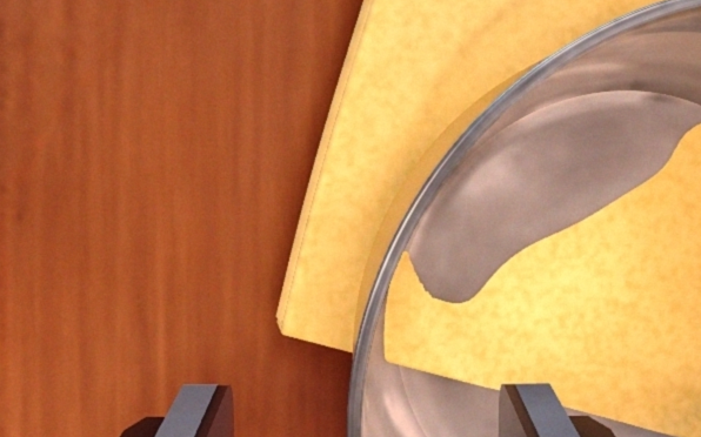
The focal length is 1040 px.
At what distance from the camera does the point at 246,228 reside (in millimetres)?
184

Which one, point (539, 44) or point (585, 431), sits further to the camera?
point (539, 44)

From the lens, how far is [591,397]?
7.66 inches

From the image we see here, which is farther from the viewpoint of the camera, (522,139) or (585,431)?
(522,139)

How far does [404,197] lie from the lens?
155mm

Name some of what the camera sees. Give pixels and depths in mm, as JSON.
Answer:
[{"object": "silver metal pot", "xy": [531, 148], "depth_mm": 184}, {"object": "yellow folded cloth", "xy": [695, 290], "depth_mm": 195}]

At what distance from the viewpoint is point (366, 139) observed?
17.8 cm

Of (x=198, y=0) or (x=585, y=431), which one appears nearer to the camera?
(x=585, y=431)

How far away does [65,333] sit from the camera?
18.2 centimetres

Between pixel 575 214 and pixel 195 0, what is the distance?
7.7 centimetres

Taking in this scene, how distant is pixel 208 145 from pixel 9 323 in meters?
0.046

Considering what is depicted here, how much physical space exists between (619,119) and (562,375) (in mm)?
48

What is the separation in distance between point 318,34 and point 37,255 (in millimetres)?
62

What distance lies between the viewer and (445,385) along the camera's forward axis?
190 millimetres

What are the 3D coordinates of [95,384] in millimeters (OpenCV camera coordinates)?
(-45, 29, 185)

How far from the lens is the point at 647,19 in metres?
0.135

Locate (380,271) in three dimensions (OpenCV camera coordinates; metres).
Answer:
(0.004, 0.007, 0.134)

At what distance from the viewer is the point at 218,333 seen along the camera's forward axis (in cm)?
18.7
